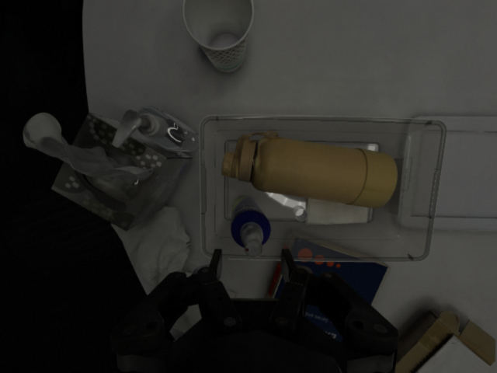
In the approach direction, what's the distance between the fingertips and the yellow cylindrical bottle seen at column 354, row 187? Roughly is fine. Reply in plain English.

Still 0.12 meters.

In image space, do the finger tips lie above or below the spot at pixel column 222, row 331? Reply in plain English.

The finger tips appear above the spot at pixel column 222, row 331 in the camera image.

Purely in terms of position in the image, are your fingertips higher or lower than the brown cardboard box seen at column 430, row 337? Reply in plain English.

In the image, the fingertips appear higher than the brown cardboard box seen at column 430, row 337.

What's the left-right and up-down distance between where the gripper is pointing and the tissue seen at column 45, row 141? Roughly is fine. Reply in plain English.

It needs 0.21 meters to the left and 0.11 meters up.

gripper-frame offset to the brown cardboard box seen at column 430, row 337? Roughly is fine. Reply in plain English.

The TCP reaches the brown cardboard box seen at column 430, row 337 after a tool-frame translation of 0.33 meters to the right, 0.23 meters down and 0.15 meters forward.

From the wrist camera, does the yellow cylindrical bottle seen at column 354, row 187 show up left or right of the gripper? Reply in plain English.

I'd say right.

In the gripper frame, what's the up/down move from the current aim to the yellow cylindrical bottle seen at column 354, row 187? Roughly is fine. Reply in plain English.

Target offset 0.05 meters up.

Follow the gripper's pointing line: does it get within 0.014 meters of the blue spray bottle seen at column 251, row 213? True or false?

false

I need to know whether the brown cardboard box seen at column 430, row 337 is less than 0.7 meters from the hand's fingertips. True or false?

true

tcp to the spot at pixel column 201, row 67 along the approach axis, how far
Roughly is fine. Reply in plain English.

0.21 meters from the fingertips.

